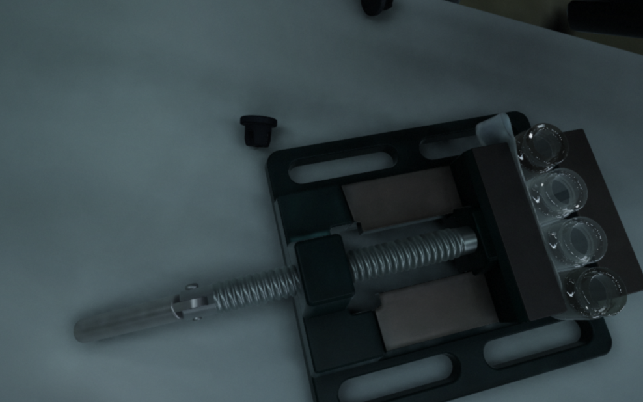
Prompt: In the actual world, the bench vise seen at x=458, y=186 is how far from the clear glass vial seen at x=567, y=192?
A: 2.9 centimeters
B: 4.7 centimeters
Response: B

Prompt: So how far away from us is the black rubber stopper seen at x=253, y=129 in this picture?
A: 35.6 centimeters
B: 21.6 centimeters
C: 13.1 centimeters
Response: B

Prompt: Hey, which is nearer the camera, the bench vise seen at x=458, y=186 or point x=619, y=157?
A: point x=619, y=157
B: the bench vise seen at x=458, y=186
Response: B

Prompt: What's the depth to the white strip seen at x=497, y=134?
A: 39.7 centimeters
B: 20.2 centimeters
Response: B

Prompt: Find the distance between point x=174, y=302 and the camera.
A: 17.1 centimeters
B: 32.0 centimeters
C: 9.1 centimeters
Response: A

